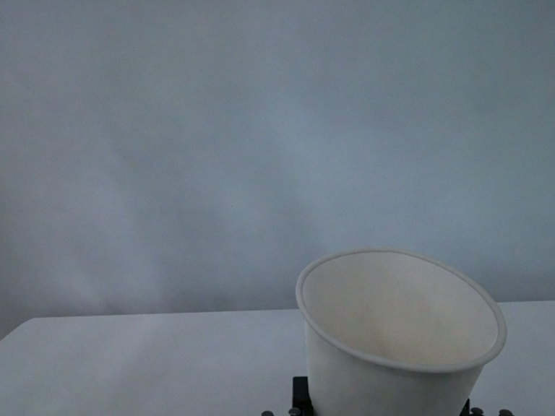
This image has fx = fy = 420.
how far ahead along the gripper direction is the paper cup at (389, 345)
Measure in inches. Answer in JSON. Answer: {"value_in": 0.5}
What is the separation between the fingertips and point (230, 410), in inches? Answer in JSON. Answer: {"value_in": 11.6}
Looking at the gripper, is the paper cup at (389, 345) off to its left or its right? Answer in JSON. Answer: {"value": "right"}
How far in front of the tool tip does point (548, 117) sit along the gripper's axis, ignoring sideways offset, in inches? Answer in JSON. Answer: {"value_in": 6.7}
In order to align with point (423, 57), should the arm translate left or right? Answer in JSON. Answer: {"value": "right"}
What's the depth of point (423, 57) in this frame, in inches? Answer in JSON. Answer: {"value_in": 14.4}
How far to the left or right of where the gripper is pointing is point (548, 117), in inches? Answer in JSON. Positive means right. Answer: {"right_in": 7.2}
How far vertically does the paper cup at (389, 345) sit from the gripper's forward line, in the gripper's own frame, in inches? Answer in JSON. Positive means up. Answer: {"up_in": 0.8}
